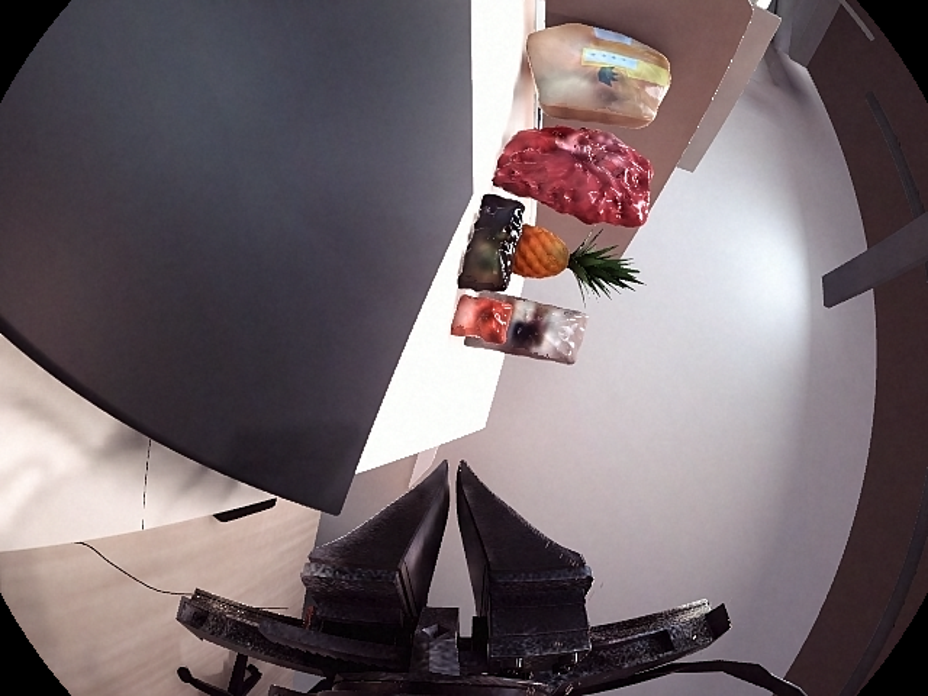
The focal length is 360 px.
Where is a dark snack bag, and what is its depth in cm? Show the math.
Pixel: (493, 213)
Edges: (469, 239), (515, 252)
Apparent size = √((515 - 469)² + (252 - 239)²) = 48 px
Physical size ≈ 5.4 cm
Distance = focal length × physical size / apparent size = 360 × 5.4 / 48 = 40.5 cm
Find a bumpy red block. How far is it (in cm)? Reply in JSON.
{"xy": [599, 186], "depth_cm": 40.3}
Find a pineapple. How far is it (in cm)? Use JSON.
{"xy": [543, 257], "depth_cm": 45.6}
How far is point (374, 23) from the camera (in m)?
0.082
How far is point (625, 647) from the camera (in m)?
0.074
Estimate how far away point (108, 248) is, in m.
0.036
